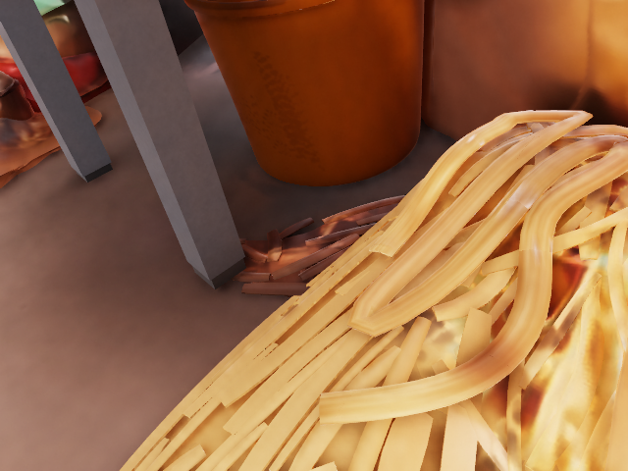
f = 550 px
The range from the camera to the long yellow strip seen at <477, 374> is 299 millimeters.
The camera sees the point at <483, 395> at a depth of 311 millimeters.
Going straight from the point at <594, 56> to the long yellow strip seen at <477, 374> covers 319 millimeters.
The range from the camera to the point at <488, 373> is 298 millimeters.
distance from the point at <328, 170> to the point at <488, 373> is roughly 356 millimeters
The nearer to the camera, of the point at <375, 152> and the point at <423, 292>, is the point at <423, 292>.
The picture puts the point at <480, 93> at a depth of 574 millimeters.
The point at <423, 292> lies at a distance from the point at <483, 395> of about 69 millimeters.
